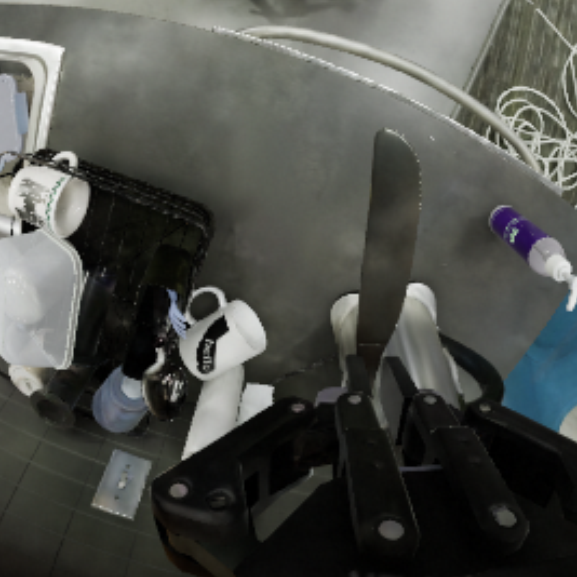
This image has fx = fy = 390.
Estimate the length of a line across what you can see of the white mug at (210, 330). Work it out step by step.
Physical span: about 12.6 cm
Edges: (179, 346), (252, 309)
Span in pixels = sqrt((252 - 179)^2 + (346 - 309)^2) = 82 px
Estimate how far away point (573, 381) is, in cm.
120.4
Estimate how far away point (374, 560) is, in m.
0.061
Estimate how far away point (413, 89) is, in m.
1.139
